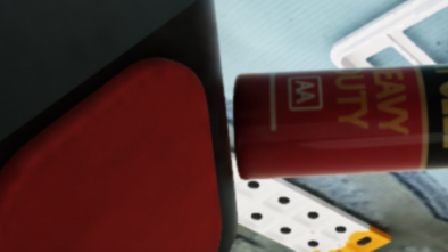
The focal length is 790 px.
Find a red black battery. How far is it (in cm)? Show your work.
Position in the image: (395, 138)
Opposite edges: (417, 65), (423, 170)
Size in the image = sqrt((423 - 417)**2 + (170 - 65)**2) = 105 px
Actual size ~ 1.4 cm
Depth = focal length * actual size / size in the image = 790 * 1.4 / 105 = 10.5 cm
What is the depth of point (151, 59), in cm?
7.8
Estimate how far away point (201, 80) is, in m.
0.088
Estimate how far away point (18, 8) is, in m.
0.082
